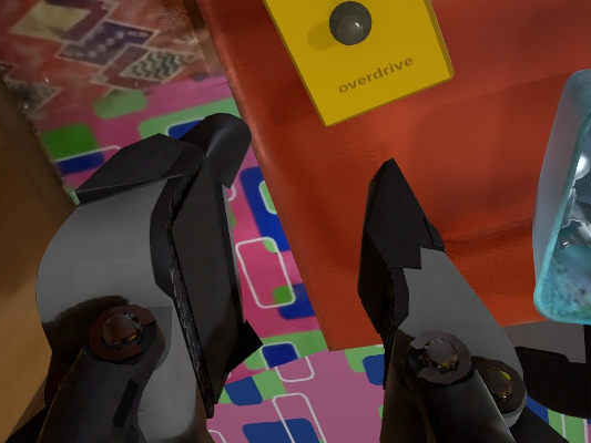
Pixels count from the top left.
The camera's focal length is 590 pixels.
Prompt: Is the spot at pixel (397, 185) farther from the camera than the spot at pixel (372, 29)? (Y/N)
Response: N

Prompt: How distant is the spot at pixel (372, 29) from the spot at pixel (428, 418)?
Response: I'd say 18.1 centimeters.

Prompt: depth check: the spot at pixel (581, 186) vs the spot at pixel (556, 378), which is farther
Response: The spot at pixel (556, 378), it's more distant.

